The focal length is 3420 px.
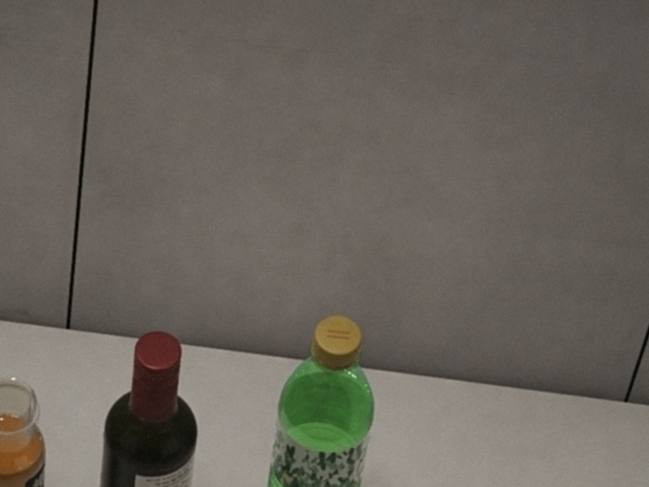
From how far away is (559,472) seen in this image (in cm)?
238.2

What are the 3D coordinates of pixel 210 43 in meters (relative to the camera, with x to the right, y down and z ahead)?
(-0.072, -0.126, 2.154)

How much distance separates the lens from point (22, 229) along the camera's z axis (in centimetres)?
233.2

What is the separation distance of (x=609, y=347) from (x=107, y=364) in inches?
13.86

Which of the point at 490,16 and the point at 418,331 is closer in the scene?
the point at 490,16

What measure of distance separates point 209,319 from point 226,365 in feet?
0.12

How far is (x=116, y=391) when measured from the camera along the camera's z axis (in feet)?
7.84

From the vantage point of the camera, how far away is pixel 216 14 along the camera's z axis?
213.1 centimetres

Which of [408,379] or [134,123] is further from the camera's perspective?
[408,379]

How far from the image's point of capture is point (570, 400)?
2420 mm

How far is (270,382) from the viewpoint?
7.892 feet

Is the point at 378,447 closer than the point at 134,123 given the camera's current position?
No

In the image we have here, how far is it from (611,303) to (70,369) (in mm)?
382

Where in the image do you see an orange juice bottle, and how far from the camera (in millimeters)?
(1,402), 2186 millimeters

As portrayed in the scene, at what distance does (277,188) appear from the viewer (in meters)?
2.27

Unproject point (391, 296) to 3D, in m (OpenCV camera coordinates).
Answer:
(0.046, 0.036, 2.354)

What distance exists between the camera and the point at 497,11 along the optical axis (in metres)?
2.10
